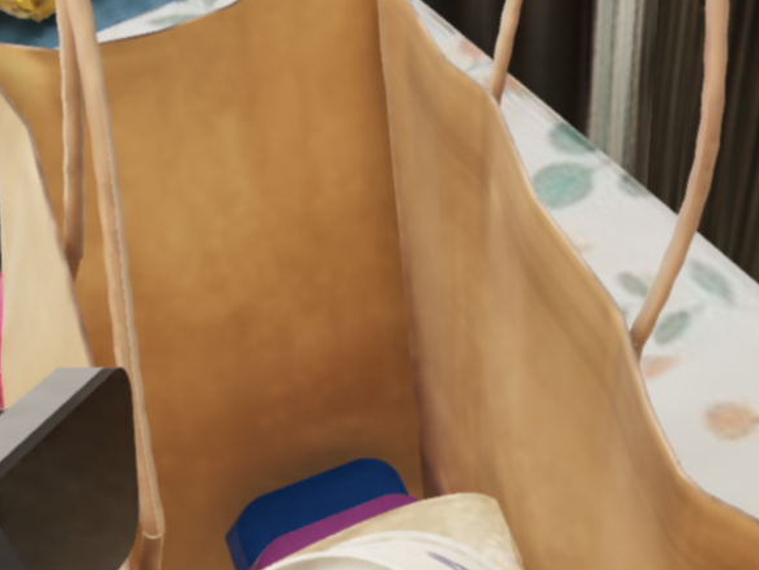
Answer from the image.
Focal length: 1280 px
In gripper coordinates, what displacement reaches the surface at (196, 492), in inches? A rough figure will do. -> left: 4 inches; down: 5 inches; forward: 10 inches
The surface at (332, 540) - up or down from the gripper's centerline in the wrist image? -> down
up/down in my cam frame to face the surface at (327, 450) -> down
